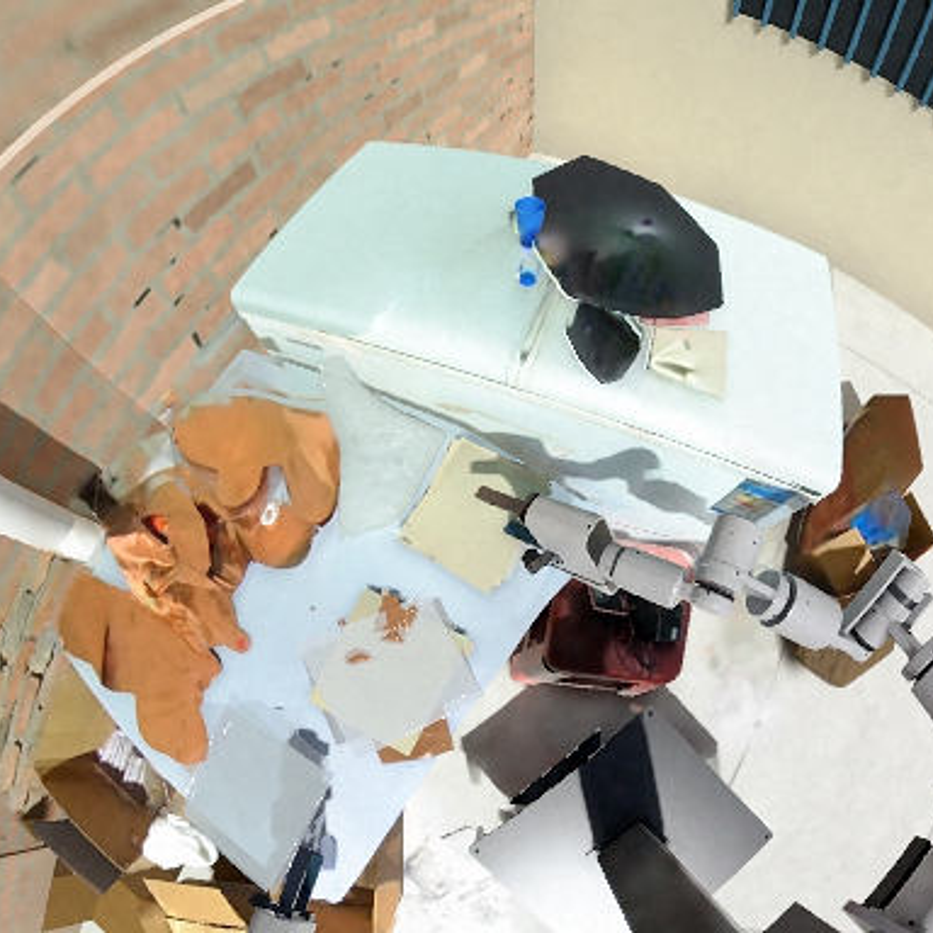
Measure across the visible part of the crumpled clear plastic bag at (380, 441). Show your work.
True span ≈ 18.1 cm
Edge pixels: (340, 447), (446, 432)
Span in the image = √((446 - 340)² + (447 - 432)²) = 107 px
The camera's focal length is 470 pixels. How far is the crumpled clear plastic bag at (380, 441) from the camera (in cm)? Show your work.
Distance = focal length × true span / span in the image = 470 × 18.1 / 107 = 79.5 cm
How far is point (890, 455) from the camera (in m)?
1.224
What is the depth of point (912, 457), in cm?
117.9
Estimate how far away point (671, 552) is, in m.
0.940
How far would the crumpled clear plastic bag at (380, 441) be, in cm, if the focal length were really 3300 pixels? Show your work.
Distance = focal length × true span / span in the image = 3300 × 18.1 / 107 = 558.2 cm
